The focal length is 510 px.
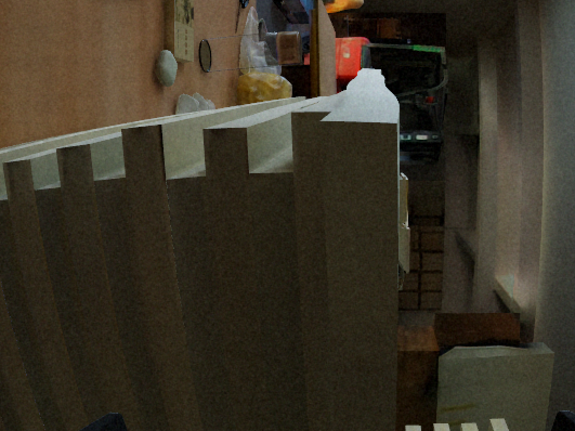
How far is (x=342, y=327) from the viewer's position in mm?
121

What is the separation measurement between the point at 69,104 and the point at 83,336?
1.281 feet

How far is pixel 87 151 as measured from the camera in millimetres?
190

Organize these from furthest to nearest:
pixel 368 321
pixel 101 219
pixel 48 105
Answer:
pixel 48 105 → pixel 101 219 → pixel 368 321

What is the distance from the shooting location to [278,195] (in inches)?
6.99

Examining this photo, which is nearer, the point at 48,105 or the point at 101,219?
the point at 101,219

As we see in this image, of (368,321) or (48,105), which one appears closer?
(368,321)

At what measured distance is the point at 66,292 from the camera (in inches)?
8.19

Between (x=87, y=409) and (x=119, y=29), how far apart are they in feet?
1.797

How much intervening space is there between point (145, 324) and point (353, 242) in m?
0.122

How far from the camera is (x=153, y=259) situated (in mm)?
194

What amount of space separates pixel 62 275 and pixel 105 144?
5.9 cm

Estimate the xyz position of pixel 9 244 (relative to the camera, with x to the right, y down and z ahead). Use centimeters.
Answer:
(-12.8, 0.9, 20.9)

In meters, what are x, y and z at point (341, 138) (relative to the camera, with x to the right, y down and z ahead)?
(0.011, -0.017, 0.108)

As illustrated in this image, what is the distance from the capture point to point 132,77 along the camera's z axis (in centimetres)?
67.5

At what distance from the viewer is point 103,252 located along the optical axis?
0.199 metres

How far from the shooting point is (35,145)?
0.243 m

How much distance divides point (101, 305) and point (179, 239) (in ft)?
0.167

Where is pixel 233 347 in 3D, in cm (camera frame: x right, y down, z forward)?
(-2.2, 5.2, 19.6)

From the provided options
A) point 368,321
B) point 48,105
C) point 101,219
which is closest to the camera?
point 368,321

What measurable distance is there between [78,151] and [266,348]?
0.108 meters

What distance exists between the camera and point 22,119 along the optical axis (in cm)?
44.3
